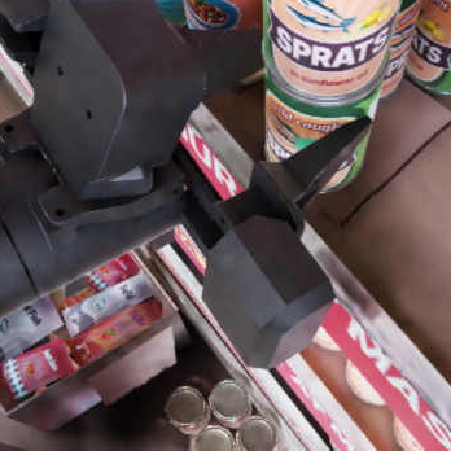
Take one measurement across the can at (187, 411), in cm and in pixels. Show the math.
Actual size ≈ 6.3 cm
Endpoints: (174, 424), (203, 396)
Size in pixels = √((203 − 174)² + (424 − 396)²) = 40 px
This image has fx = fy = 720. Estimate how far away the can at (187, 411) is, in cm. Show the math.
Distance from the camera = focal length × actual size / size in pixels = 720 × 6.3 / 40 = 113.4 cm
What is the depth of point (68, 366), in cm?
108.7
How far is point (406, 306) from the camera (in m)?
0.35
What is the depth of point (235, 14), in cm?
35.0
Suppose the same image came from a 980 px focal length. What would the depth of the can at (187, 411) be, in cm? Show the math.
Distance from the camera = focal length × actual size / size in pixels = 980 × 6.3 / 40 = 154.3 cm
